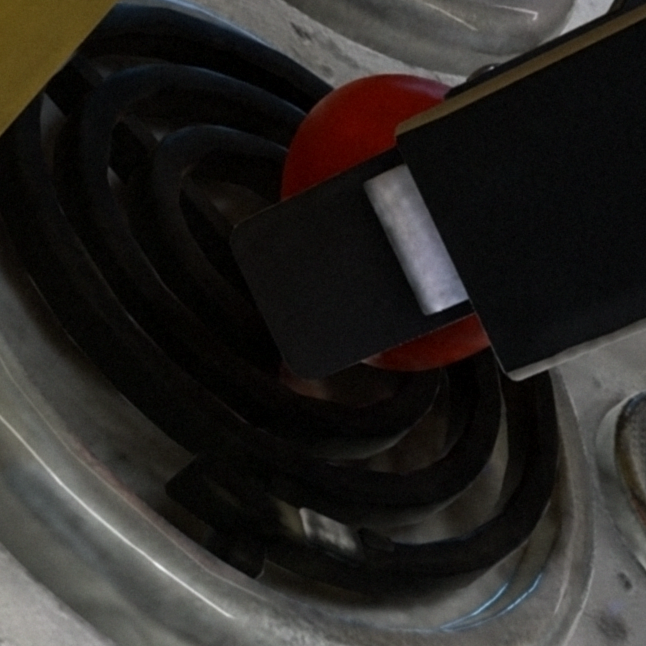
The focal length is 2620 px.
Need depth of the spot at (278, 421) from the camera. Measure in cm. Just the number.
36.0
In terms of distance to the camera, which is greater: the spot at (283, 633) or the spot at (155, 124)?
spot at (155, 124)
Please verify whether the lens is less than 20 centimetres from the spot at (437, 100). Write 1 for yes and 0 for no.
0
